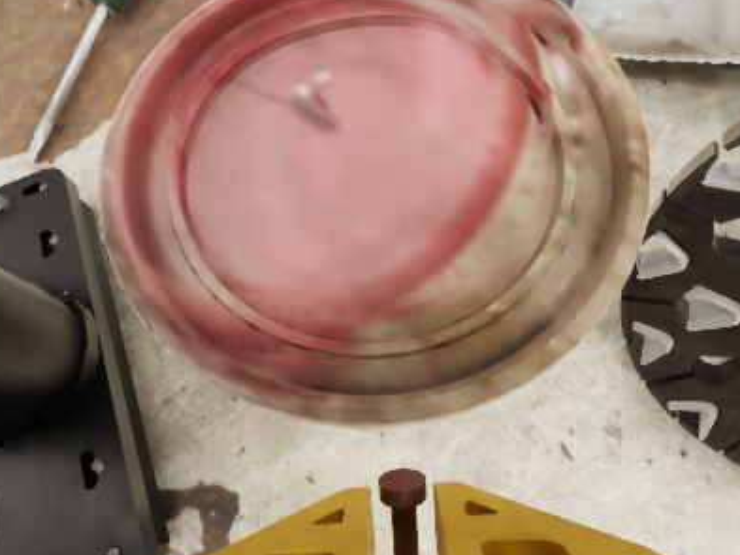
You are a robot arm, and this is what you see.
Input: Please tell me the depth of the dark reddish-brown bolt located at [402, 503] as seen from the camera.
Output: ~8.2 centimeters
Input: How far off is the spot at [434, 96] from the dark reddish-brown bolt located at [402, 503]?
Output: ~11.9 centimeters
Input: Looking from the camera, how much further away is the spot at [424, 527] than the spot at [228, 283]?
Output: ~6.9 centimeters
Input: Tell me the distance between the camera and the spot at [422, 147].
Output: ~14.8 centimeters
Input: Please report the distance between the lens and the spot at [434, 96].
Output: ~15.5 centimeters
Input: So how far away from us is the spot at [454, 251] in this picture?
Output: ~13.6 centimeters
